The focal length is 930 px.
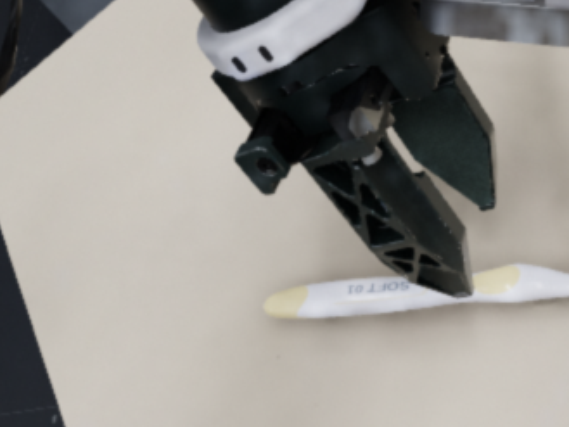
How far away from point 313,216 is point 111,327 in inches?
4.30

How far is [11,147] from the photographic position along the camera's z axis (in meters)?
0.570

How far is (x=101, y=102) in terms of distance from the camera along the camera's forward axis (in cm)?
54.7

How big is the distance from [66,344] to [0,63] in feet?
0.580

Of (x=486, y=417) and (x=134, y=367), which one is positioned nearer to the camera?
(x=486, y=417)

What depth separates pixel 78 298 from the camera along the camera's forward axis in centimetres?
45.4

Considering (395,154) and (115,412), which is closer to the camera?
(395,154)

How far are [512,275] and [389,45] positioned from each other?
0.113 m

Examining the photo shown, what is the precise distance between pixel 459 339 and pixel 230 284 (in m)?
0.115

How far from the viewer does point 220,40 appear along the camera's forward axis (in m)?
0.246

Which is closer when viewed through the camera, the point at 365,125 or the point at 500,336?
the point at 365,125

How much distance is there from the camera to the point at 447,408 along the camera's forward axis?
317 mm

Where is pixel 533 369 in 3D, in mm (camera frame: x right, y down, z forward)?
(84, 52, 309)

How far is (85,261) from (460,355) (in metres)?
0.217

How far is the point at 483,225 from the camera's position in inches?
13.94

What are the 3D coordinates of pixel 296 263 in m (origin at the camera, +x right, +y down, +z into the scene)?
(0.005, 0.021, 0.392)

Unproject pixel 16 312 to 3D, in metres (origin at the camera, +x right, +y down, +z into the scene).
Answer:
(-0.524, 0.193, 1.812)

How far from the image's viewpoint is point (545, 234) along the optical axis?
1.107 feet

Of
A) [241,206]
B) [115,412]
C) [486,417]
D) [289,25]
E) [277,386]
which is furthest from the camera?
[241,206]

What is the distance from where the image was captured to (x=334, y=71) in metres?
0.242

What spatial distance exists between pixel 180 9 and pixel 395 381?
0.309m

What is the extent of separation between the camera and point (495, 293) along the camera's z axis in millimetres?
320

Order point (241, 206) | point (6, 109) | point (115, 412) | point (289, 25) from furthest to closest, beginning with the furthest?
1. point (6, 109)
2. point (241, 206)
3. point (115, 412)
4. point (289, 25)
